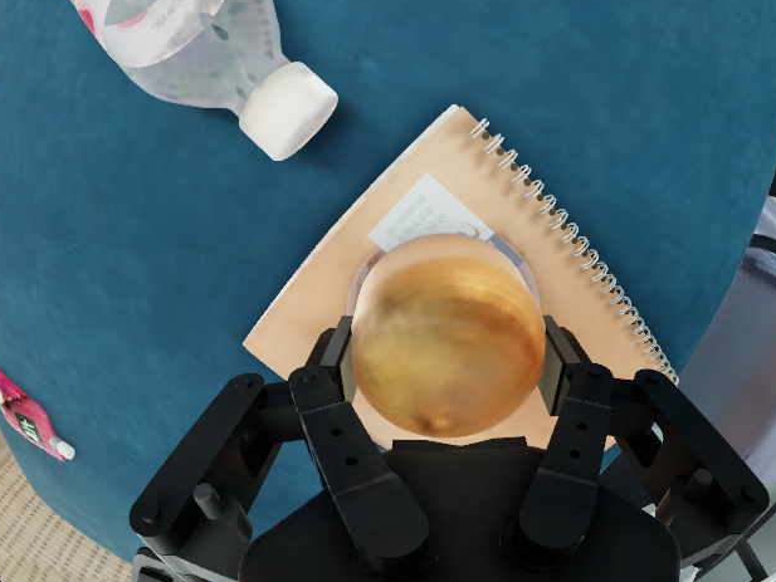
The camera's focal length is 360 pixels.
**gripper aperture needed for the golden-brown dome at (478, 363)?
A) 3.9 centimetres
B) 6.5 centimetres**
B) 6.5 centimetres

**How far is the clear plastic bottle at (188, 11) from where the picture was taken?
A) 7.1 centimetres
B) 1.0 centimetres
C) 3.7 centimetres
D) 1.9 centimetres**
A) 7.1 centimetres

